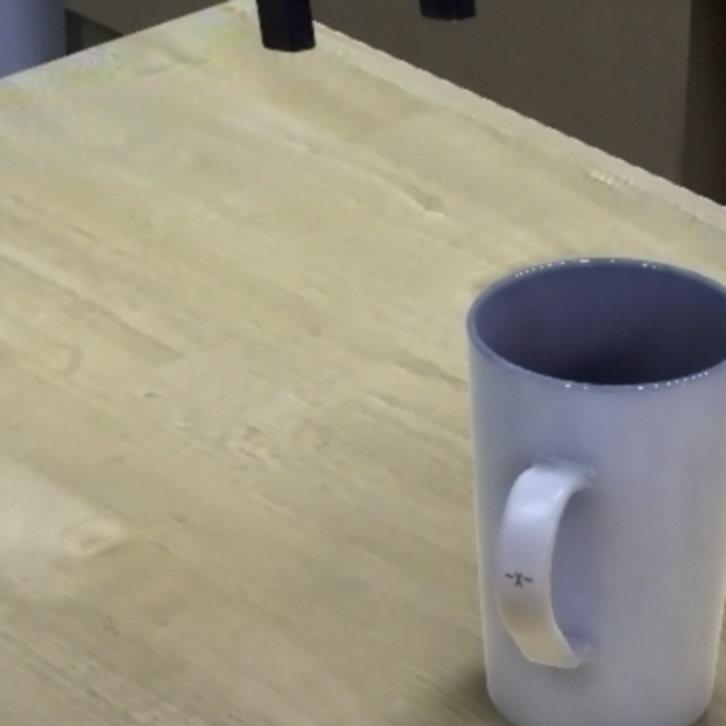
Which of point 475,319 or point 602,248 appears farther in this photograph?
point 602,248

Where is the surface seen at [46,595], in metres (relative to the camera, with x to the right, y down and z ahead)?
(-0.100, 0.074, 1.388)

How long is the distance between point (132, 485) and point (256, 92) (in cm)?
31.9

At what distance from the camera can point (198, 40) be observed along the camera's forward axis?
177.6 cm

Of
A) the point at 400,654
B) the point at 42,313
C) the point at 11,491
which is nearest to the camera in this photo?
the point at 400,654

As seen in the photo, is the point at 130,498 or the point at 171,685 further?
the point at 130,498

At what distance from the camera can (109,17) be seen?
2925 millimetres

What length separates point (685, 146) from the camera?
2.511m

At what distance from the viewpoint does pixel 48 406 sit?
1.499 m

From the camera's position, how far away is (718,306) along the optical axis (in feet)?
4.266

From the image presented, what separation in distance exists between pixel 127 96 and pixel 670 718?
0.503 meters

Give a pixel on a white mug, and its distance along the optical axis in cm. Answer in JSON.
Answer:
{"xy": [652, 500], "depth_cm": 126.3}

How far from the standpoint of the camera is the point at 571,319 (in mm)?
1321

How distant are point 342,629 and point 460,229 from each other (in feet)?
0.946

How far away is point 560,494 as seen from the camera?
1.236 metres

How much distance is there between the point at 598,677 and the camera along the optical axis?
1294 mm

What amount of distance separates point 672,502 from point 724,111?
1280 millimetres

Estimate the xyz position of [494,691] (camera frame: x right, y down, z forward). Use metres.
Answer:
(0.040, 0.099, 1.325)
